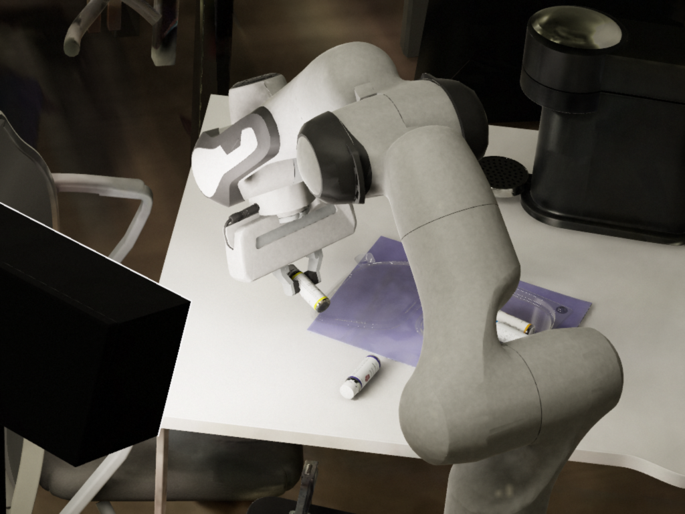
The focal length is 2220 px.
<question>Under 6 meters from the camera, the white bottle at (x=304, y=285)? True or false?</question>
<answer>true</answer>
<question>Camera distance of the surface at (x=386, y=253)? Answer in metres. Roughly is fine. Digits only.</question>
<answer>3.2</answer>
<question>Say the depth of the surface at (x=674, y=110). Answer in metres. Roughly is fine. Digits only.</question>
<answer>3.2</answer>
<question>Tell me the distance from the viewpoint to the surface at (x=542, y=430). Answer in metres. Roughly is fine. Digits only.</question>
<answer>2.3</answer>
<question>What is the depth value of the surface at (x=69, y=191)? Answer in metres. Roughly is fine. Digits only.</question>
<answer>3.4</answer>
<question>At what distance from the camera does the surface at (x=495, y=448) appear? Answer in metres. Roughly is fine. Digits only.</question>
<answer>2.3</answer>
<question>Between the surface at (x=449, y=271) and the surface at (x=277, y=211), which is nearer the lens?</question>
<answer>surface at (x=449, y=271)</answer>
<question>How far does the surface at (x=495, y=448) sit from the white bottle at (x=304, y=285)? Answer in metres. Roughly is fine. Digits only.</question>
<answer>0.7</answer>
